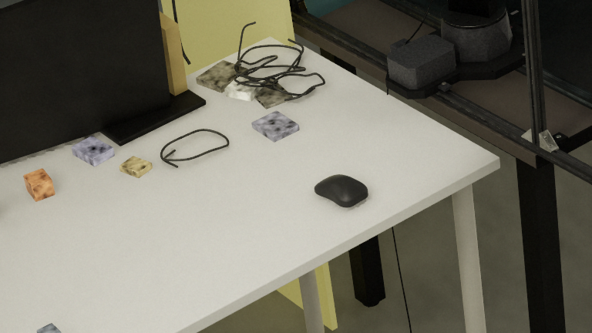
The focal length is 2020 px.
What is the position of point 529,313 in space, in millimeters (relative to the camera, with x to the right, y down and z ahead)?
(451, 283, 3905)

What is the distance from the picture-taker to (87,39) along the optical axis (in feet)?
12.182

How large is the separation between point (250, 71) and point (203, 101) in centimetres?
11.6

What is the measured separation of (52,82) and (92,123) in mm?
134

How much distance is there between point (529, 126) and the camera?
3656 mm

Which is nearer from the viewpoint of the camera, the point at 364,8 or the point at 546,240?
the point at 546,240

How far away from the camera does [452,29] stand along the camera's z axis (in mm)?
3785

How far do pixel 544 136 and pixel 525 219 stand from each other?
0.274 meters

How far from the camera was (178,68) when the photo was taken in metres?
3.884

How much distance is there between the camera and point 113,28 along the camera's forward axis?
3724 millimetres

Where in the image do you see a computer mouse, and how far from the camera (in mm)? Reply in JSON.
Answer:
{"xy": [339, 187], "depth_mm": 3538}

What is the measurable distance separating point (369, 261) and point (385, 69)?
658 mm

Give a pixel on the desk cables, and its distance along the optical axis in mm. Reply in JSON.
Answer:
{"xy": [305, 75], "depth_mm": 3913}

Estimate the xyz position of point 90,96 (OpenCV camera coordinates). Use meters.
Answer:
(-0.385, -0.131, 3.789)

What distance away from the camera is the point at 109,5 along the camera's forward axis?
3691 mm

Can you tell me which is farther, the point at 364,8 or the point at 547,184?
the point at 364,8

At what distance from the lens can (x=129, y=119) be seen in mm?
3858

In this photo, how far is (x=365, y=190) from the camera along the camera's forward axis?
3541 mm

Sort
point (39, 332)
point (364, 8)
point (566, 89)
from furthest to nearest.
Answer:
point (364, 8) > point (566, 89) > point (39, 332)
